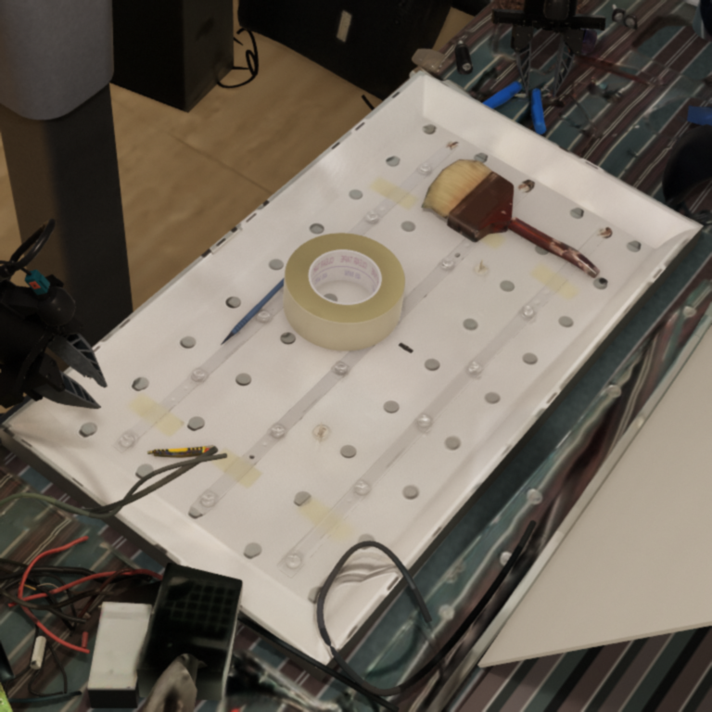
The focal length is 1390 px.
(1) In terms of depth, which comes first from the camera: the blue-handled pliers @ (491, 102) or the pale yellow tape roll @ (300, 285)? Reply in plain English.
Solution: The pale yellow tape roll, by the look of it.
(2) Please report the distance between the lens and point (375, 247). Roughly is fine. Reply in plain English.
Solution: About 1.6m from the camera.
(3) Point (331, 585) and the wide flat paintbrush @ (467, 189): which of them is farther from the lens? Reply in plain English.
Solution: I'd go with the wide flat paintbrush @ (467, 189).
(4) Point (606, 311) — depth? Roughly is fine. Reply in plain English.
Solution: It's about 1.6m away.
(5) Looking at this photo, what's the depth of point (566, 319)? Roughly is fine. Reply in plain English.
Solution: About 1.6m.
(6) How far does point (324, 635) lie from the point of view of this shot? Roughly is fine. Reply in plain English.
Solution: I'd say 1.3m.
